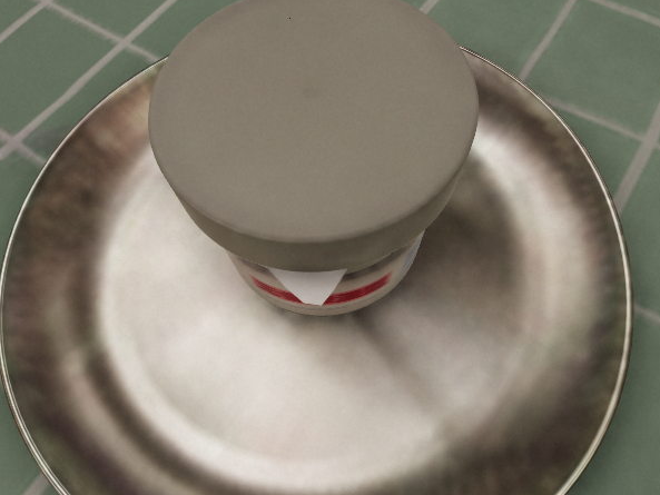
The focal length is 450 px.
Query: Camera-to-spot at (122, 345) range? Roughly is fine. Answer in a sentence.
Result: The depth of the spot at (122, 345) is 4 inches.
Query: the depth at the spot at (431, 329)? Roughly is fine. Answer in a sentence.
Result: The estimated depth of the spot at (431, 329) from the camera is 4 inches.
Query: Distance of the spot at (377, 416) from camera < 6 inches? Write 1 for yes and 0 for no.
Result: 1
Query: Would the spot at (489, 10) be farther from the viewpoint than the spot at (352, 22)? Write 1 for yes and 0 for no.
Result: 1
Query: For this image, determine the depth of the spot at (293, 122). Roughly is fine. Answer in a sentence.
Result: The distance between the camera and the spot at (293, 122) comes out to 3 inches.
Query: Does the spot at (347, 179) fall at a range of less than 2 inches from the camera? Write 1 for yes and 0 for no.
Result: 0
